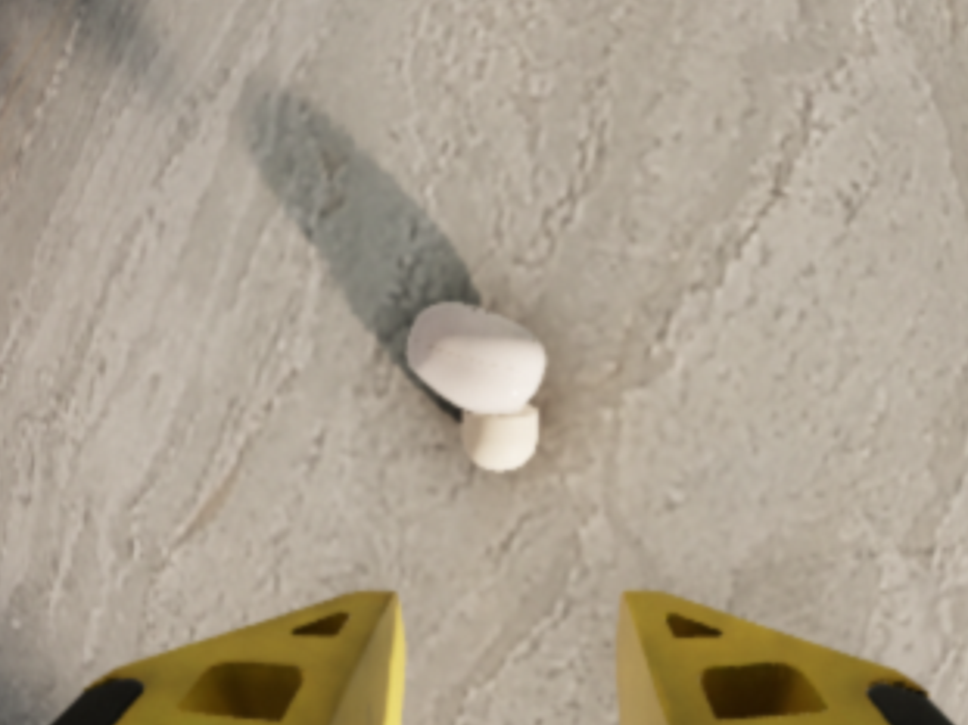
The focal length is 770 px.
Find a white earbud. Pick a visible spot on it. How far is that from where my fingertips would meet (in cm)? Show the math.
Where the fingertips would meet: at (507, 619), depth ≈ 9.7 cm
White earbud: at (508, 356), depth ≈ 11.1 cm
Ahead = object depth - fingertip depth = 11.1 - 9.7 = 1.4 cm
Right of the fingertips ≈ 0.0 cm
Down from the fingertips ≈ -3.5 cm
Straight-line distance = sqrt(ahead^2 + right^2 + down^2) = sqrt(1.4^2 + 0.0^2 + (-3.5)^2) = 3.8 cm
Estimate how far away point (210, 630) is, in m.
0.13
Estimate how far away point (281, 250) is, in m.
0.13
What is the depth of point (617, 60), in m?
0.12
